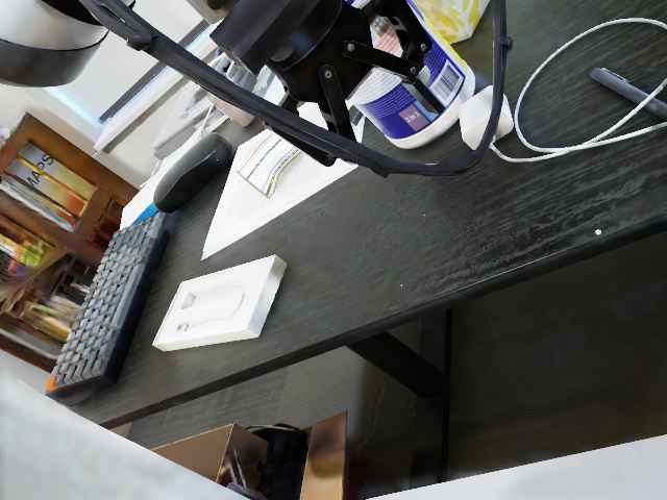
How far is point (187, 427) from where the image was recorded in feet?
7.042

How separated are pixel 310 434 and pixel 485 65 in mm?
989

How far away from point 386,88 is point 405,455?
1.021 m

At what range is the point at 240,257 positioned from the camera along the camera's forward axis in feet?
2.660

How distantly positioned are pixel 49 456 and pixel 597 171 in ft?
1.423

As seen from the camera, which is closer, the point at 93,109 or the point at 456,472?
the point at 456,472

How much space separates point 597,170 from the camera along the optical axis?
464 millimetres

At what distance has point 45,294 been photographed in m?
2.005

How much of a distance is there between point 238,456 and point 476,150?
45.52 inches

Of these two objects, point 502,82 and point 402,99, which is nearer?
point 502,82

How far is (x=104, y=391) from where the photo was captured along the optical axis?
0.882m

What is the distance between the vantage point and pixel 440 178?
23.51 inches

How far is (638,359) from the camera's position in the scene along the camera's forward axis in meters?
1.158

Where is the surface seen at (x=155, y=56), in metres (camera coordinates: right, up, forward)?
(-0.066, 0.071, 0.239)

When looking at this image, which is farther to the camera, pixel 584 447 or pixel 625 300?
pixel 625 300

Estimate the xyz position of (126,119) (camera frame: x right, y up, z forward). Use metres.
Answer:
(-0.532, 0.337, 1.662)

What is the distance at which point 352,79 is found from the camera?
19.28 inches
